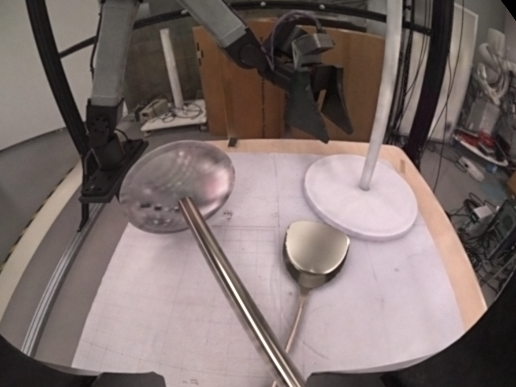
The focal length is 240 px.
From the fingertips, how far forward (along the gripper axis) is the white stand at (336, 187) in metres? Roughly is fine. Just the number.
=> 0.29
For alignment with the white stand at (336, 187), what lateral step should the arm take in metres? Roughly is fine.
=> right 0.17
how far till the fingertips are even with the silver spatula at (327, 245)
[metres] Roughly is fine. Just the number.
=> 0.19
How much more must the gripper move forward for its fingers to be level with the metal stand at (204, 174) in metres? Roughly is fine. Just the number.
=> 0.19
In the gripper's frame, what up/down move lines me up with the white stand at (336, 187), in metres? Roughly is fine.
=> up 0.08
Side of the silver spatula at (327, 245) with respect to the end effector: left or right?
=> right
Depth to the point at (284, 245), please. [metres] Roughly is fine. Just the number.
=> 0.28
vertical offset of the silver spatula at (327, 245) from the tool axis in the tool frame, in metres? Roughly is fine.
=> up 0.01
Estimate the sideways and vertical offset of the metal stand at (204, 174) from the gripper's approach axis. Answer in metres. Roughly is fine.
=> left 0.03; up 0.09
